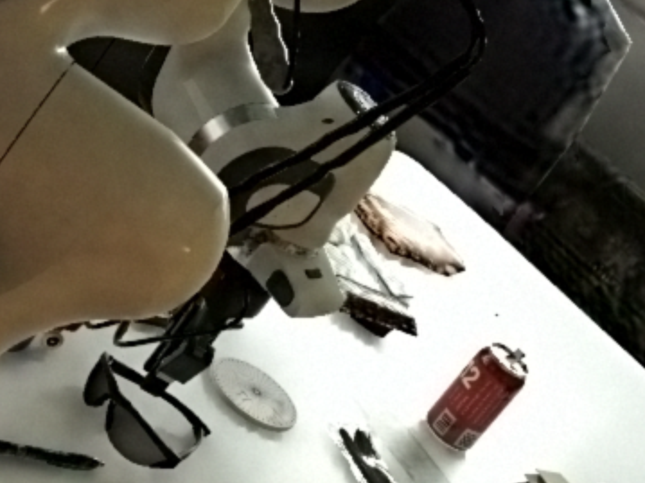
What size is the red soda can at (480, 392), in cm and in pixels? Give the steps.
Physical span ≈ 13.8 cm
Edges: (440, 440), (518, 348)
Span in the image = √((518 - 440)² + (440 - 348)²) = 121 px
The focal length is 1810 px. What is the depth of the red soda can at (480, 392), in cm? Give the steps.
Distance from the camera = focal length × physical span / span in the image = 1810 × 13.8 / 121 = 206.4 cm
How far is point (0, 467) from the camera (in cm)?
148.3
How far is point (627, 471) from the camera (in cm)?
238.5
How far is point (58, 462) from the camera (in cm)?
153.5
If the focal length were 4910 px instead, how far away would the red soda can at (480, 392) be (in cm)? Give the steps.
Distance from the camera = focal length × physical span / span in the image = 4910 × 13.8 / 121 = 560.0 cm
